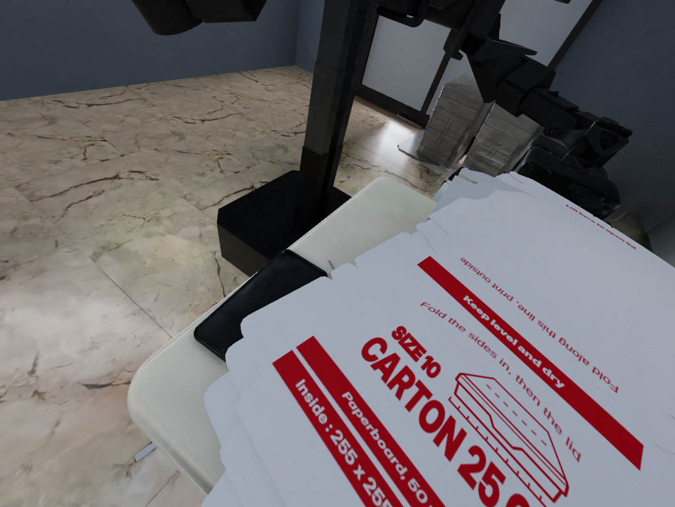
<question>depth from camera for the point at (621, 313)
(in centimeters) Leave out the unit.</question>
<answer>34.3</answer>
<question>Depth-wise, which is further back, the point at (416, 418) or the flat cardboard carton near (253, 476)?</question>
<answer>point at (416, 418)</answer>
<question>Between the flat cardboard carton near (253, 476) and the point at (204, 439), how far is it? (in centimeters) Leave out the unit.</question>
<answer>10.3</answer>
<question>Which one is less deep in the scene, the point at (474, 466) or the point at (204, 439)?</question>
<answer>point at (474, 466)</answer>
<question>I'd like the distance from the camera to the point at (546, 270). (in centimeters) Leave out the unit.</question>
<answer>36.6</answer>
<question>Depth of the point at (513, 337) from the viewer? (in centimeters) Leave out the unit.</question>
<answer>28.7</answer>
<question>What's the distance from my viewpoint to the point at (457, 27)? (in centimeters) Leave out the unit.</question>
<answer>31.0</answer>
